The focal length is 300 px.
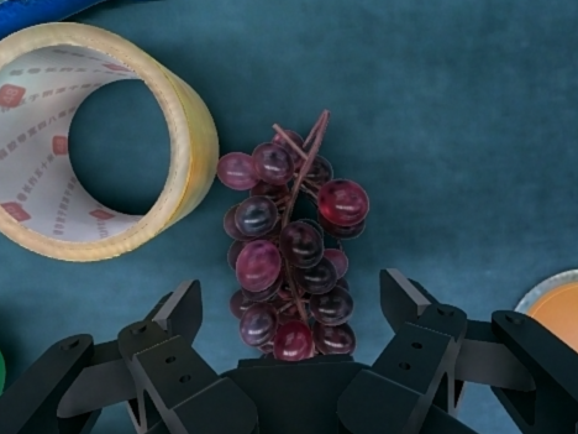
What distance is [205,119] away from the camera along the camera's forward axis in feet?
0.465

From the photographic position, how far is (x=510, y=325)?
94mm

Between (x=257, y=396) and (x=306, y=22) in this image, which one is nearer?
(x=257, y=396)

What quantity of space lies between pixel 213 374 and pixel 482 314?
179 mm

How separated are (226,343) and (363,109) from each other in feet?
0.519

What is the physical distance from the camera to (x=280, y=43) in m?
0.154

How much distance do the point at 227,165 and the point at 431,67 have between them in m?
0.122

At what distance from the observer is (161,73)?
0.353 ft

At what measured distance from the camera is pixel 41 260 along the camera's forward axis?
17.6 cm

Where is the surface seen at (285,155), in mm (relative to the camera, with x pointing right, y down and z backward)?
(-1, -28, -131)

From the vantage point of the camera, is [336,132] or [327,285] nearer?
[327,285]

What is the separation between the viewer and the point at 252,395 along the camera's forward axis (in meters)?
0.075

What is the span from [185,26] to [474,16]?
155 mm

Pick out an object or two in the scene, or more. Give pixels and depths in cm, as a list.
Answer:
- red grapes (337, 208): 12.0 cm
- tape roll (0, 127): 12.1 cm

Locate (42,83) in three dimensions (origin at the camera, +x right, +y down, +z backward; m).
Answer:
(-0.108, -0.059, -0.126)

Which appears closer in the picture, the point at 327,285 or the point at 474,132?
the point at 327,285

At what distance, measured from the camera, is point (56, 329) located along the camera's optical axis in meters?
0.185

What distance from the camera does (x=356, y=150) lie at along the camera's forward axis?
0.167 metres
